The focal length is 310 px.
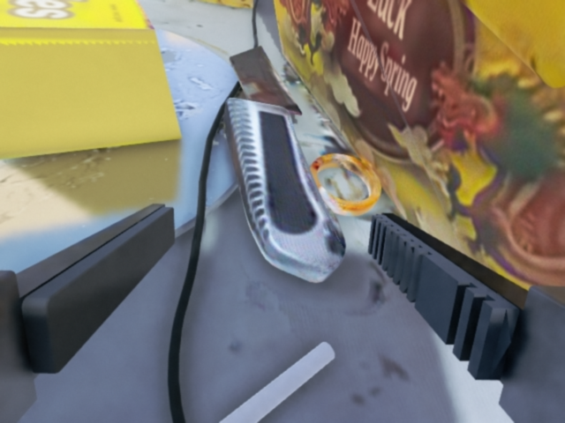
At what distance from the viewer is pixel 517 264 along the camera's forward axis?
0.123 metres

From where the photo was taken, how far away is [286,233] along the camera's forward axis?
0.140 metres

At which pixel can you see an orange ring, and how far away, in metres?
(341,159), 0.200 metres

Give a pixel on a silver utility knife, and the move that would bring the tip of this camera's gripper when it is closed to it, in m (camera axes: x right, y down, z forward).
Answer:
[272,167], offset (-0.003, -0.029, 0.068)

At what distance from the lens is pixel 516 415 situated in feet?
0.140

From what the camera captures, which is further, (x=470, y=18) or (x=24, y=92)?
(x=24, y=92)

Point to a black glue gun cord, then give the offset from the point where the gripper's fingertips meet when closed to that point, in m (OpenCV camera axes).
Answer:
[173, 373], offset (-0.037, 0.054, 0.017)

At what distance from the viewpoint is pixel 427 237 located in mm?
73

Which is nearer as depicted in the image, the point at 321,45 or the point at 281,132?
the point at 281,132

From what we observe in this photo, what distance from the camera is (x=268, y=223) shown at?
142 millimetres

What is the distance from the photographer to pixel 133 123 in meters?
0.168

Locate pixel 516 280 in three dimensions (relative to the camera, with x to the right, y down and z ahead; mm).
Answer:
(96, 29, 126)

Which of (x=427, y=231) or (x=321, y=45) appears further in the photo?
(x=321, y=45)

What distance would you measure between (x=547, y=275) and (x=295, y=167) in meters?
0.116

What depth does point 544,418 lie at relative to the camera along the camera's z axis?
0.126ft

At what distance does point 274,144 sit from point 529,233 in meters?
0.123

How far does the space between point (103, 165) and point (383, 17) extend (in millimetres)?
158

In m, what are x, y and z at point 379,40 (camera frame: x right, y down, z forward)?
(0.047, -0.083, 0.149)

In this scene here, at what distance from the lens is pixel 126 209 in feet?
0.491
